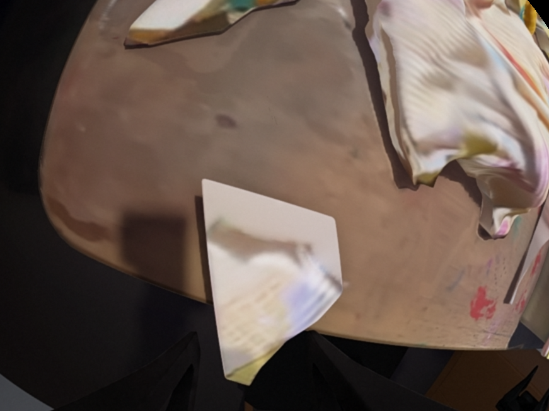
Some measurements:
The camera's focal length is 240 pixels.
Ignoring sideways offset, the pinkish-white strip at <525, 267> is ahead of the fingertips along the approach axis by 2.4 centimeters.
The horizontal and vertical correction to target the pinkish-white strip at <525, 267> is 25.0 centimeters to the right and 0.6 centimeters up.
